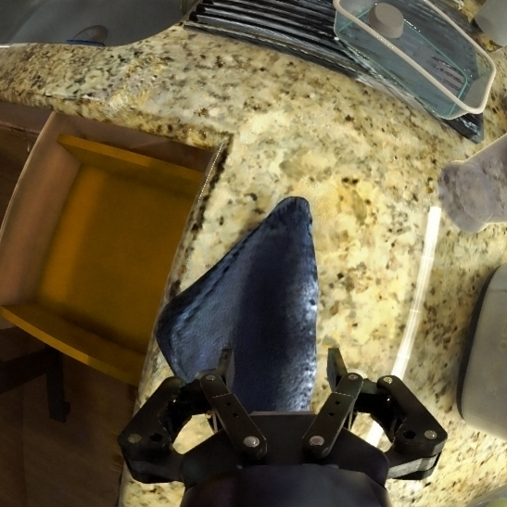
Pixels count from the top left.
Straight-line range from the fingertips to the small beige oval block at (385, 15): four hundred nine millimetres.
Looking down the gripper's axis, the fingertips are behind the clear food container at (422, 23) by one hundred fifty millimetres.
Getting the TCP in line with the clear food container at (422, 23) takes two hundred one millimetres to the right and three hundred seventy-one millimetres up.
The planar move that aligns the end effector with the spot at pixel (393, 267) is one hundred eleven millimetres to the right and forty-five millimetres up.
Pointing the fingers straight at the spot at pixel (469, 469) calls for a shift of two hundred sixty-two millimetres to the right and two hundred thirty-eight millimetres down.
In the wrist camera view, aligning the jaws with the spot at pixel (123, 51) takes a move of one hundred eighty-three millimetres to the left and two hundred ninety-four millimetres up.
